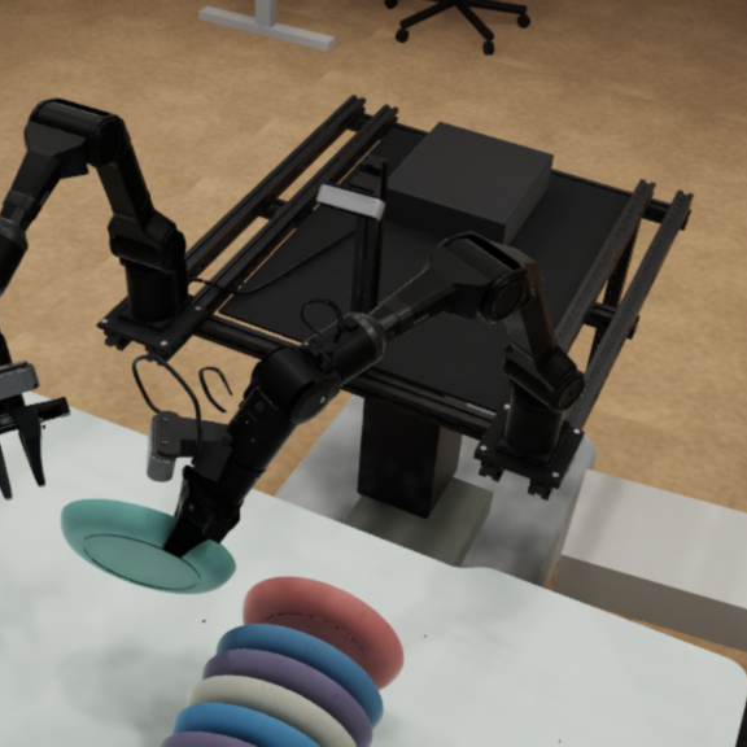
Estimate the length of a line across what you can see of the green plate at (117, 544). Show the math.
Actual size ≈ 19.2 cm
Edge pixels: (61, 519), (232, 576)
Size in pixels = √((232 - 61)² + (576 - 519)²) = 180 px
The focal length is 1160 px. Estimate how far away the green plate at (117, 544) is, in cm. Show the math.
Depth = focal length · actual size / size in pixels = 1160 · 19.2 / 180 = 123.7 cm
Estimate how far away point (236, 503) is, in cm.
116.5
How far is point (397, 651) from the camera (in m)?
1.293
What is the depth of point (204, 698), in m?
1.190
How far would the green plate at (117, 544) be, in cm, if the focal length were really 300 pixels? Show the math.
Depth = focal length · actual size / size in pixels = 300 · 19.2 / 180 = 32.0 cm
